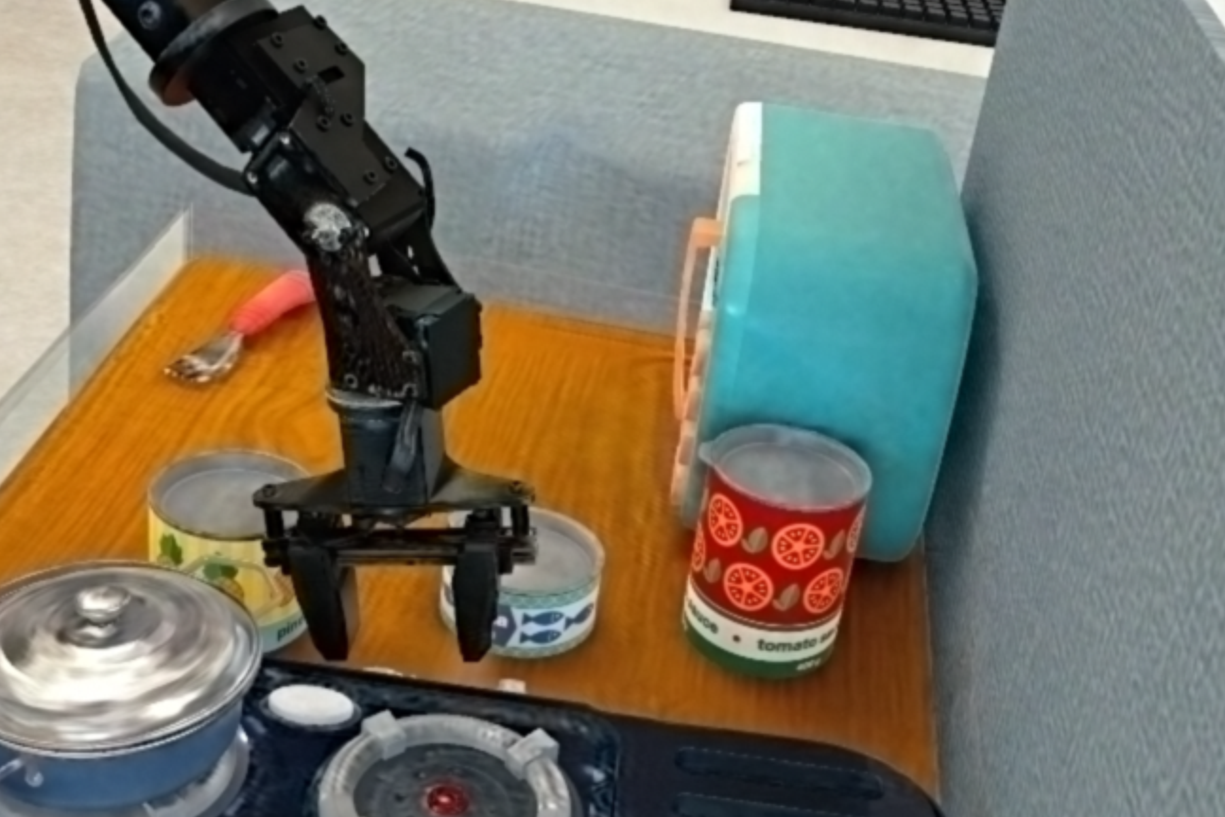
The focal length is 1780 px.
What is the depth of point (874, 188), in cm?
80.3
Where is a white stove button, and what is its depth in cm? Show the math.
Pixel: (290, 702)
Endpoints: (268, 704), (351, 704)
Span in the image = 351 - 268 = 83 px
Physical span ≈ 2.8 cm
Distance = focal length × physical span / span in the image = 1780 × 2.8 / 83 = 60.0 cm
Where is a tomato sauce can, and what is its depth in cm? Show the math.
Pixel: (791, 532)
Endpoints: (763, 677), (789, 425)
Span in the image = √((789 - 763)² + (677 - 425)²) = 253 px
Physical span ≈ 10.5 cm
Distance = focal length × physical span / span in the image = 1780 × 10.5 / 253 = 73.9 cm
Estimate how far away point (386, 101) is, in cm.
107.2
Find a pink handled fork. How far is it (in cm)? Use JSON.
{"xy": [284, 299], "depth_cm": 93.7}
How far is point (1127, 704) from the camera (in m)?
0.481
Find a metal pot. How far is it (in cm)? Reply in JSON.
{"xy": [135, 778], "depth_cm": 53.7}
